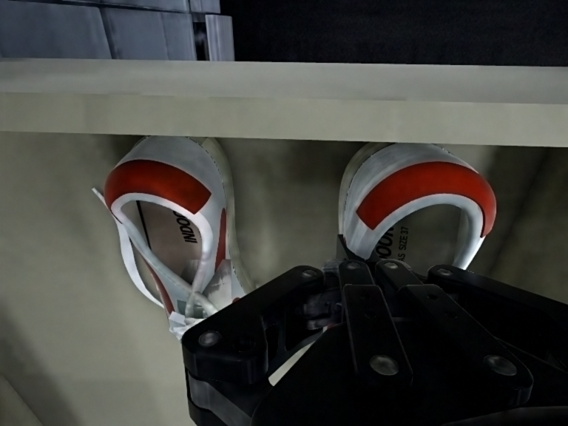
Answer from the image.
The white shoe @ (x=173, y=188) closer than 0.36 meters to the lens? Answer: yep
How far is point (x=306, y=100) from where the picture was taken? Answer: 0.10 meters
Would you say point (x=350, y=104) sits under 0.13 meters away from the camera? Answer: yep
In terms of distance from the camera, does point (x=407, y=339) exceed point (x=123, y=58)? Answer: nope
